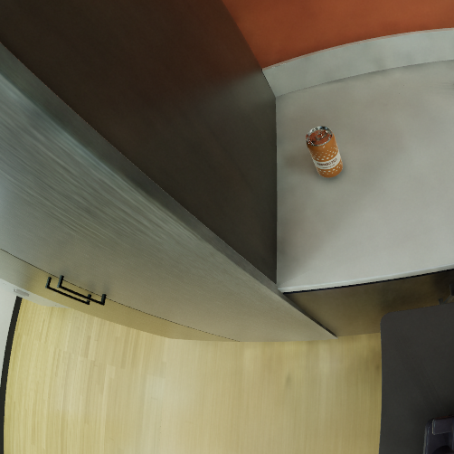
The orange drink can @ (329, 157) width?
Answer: 5.5 centimeters.
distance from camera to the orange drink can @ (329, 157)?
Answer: 50.3 centimeters.
